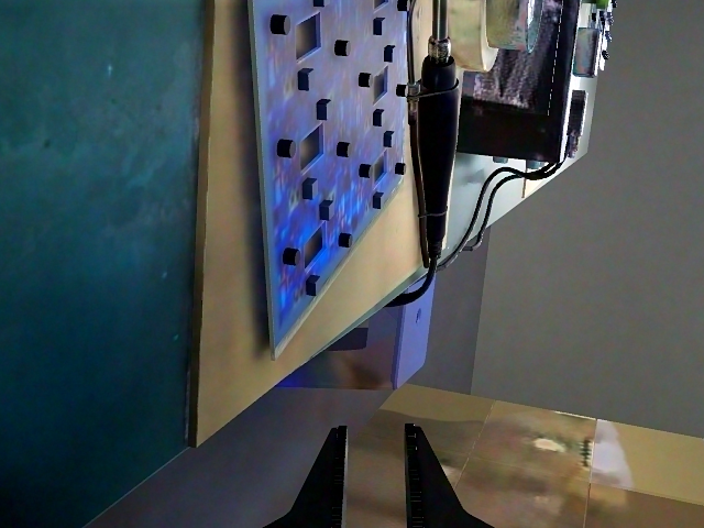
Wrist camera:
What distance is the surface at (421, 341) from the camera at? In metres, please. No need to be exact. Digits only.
1.68
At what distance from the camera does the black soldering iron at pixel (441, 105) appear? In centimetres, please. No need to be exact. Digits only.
45
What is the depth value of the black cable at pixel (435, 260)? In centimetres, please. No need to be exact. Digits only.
52
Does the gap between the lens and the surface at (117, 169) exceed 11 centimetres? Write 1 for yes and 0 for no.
1
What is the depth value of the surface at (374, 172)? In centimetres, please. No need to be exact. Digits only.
41
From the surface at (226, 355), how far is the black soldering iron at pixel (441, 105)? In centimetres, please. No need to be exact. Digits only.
22
